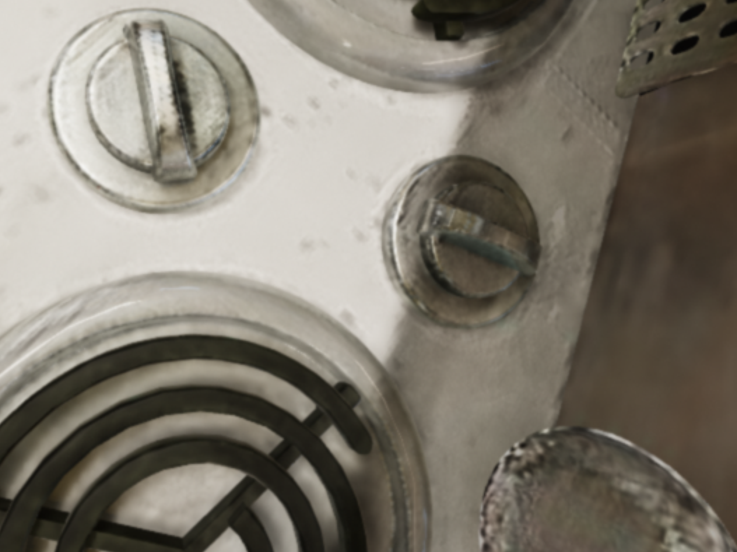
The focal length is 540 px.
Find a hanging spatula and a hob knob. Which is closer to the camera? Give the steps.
Hanging spatula: at (653, 76), depth ≈ 10.2 cm
Hob knob: at (141, 98), depth ≈ 12.8 cm
Compare the depths: 10.2 < 12.8
Answer: hanging spatula
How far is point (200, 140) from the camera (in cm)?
13.4
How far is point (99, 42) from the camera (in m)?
0.13
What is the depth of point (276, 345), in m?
0.14
